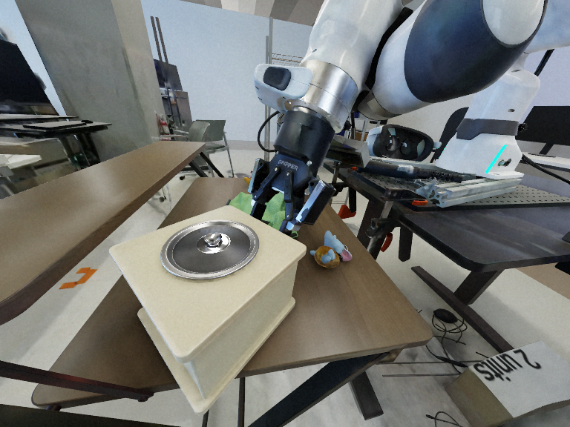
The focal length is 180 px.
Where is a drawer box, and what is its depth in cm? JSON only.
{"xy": [223, 339], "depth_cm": 15.1}
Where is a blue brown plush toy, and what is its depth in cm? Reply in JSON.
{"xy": [332, 247], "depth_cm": 34.9}
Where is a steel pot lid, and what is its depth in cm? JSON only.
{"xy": [217, 244], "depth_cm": 19.6}
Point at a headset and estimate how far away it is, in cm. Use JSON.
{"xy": [397, 137], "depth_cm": 65.7}
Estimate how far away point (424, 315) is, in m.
1.024
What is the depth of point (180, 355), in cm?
11.1
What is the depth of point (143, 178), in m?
0.310
